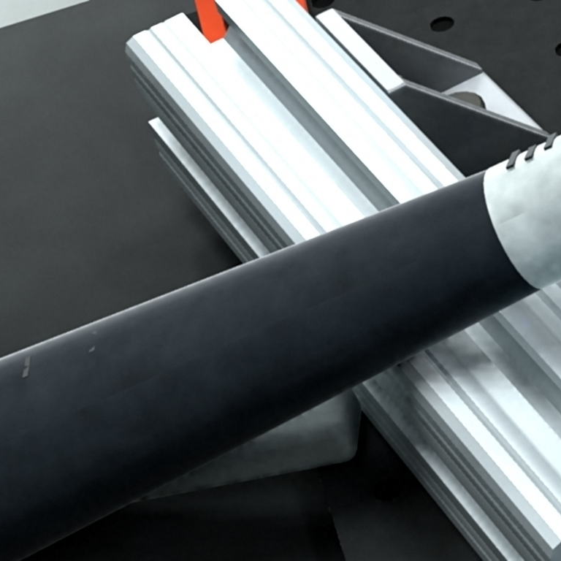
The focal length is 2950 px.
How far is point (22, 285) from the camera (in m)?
0.710
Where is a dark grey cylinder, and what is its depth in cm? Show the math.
Position in the image: (406, 275)
Endpoints: (291, 245), (360, 383)
Apparent size = √((360 - 291)² + (383 - 245)²) = 154 px
Actual size ≈ 3.0 cm
Distance from the camera = focal length × actual size / apparent size = 2950 × 3.0 / 154 = 57.5 cm
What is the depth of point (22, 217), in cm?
73.1
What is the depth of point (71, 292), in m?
0.704
